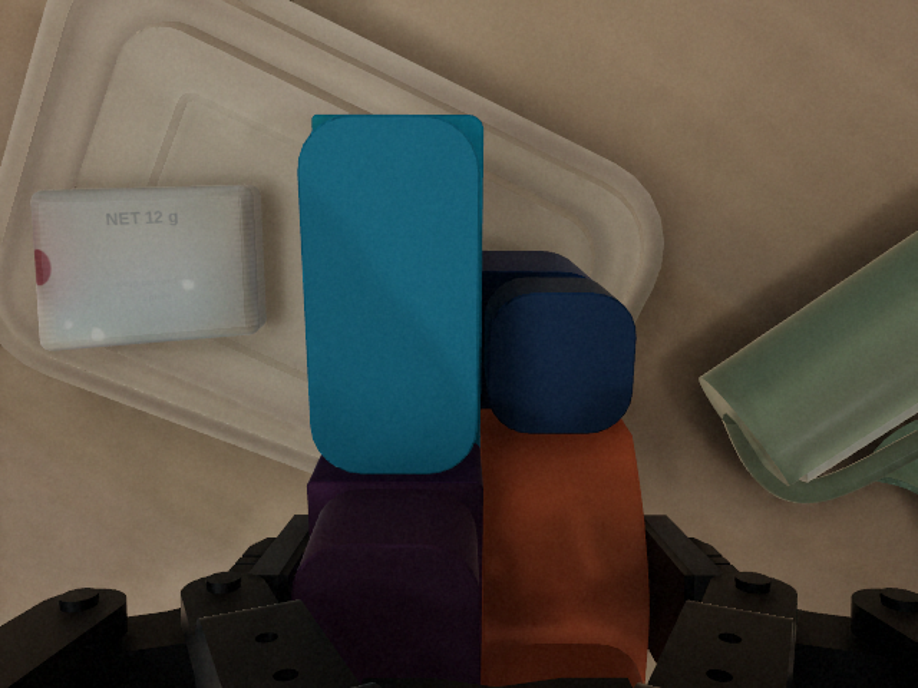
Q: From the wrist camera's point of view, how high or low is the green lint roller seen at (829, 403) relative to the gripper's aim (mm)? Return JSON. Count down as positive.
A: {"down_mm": -24}
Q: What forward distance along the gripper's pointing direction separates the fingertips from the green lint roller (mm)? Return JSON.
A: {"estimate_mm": 71}
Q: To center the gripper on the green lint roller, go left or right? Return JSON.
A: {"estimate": "right"}
